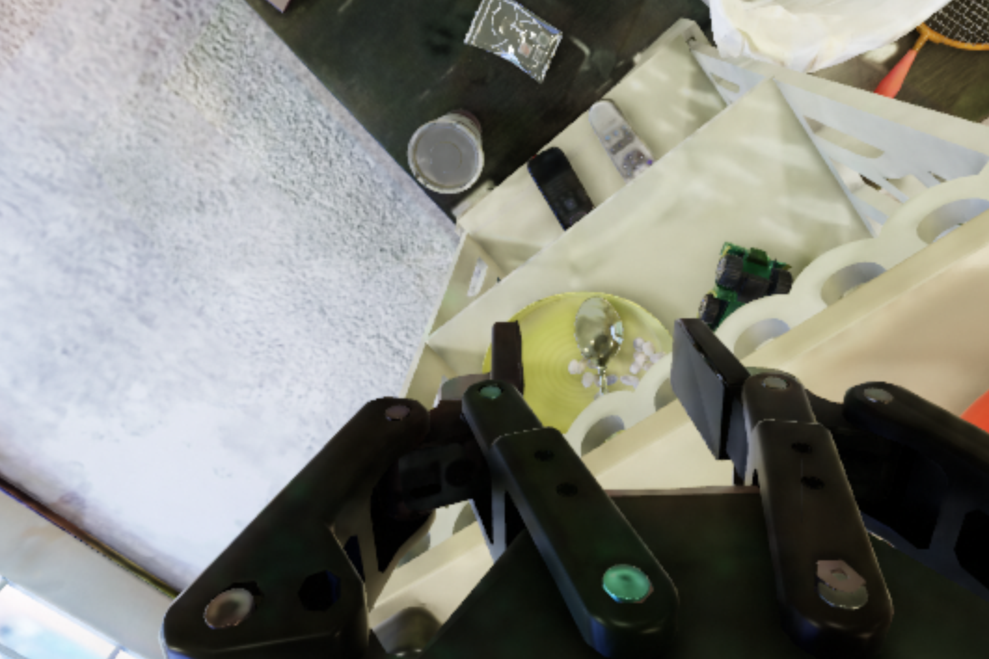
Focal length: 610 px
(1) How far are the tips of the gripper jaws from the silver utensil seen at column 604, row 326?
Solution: Estimated at 15.3 in.
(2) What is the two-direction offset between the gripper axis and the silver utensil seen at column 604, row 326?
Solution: Aligning the claw with the silver utensil seen at column 604, row 326 in the gripper's own frame takes 2.9 in right and 5.7 in down.
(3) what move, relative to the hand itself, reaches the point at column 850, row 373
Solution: 3.2 in right, 0.5 in down and 0.3 in forward, relative to the hand.
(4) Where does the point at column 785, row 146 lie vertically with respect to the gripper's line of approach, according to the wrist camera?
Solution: Looks like 0.6 in up.
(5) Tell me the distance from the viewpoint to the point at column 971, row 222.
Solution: Close to 7.0 in.
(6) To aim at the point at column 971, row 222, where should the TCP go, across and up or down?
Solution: Jog 4.4 in right and 1.3 in up.
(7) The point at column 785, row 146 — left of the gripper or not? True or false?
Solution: False.
